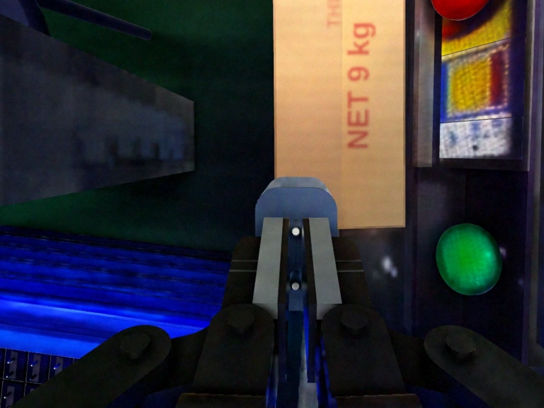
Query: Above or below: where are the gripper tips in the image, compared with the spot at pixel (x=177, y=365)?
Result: above
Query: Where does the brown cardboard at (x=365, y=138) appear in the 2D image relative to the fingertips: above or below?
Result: above
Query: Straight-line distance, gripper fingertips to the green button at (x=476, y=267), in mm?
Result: 163 millimetres
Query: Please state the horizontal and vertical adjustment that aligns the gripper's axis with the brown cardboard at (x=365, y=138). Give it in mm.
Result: 43 millimetres to the right and 34 millimetres down
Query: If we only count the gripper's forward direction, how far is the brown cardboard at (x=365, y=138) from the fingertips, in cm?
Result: 17.7 centimetres
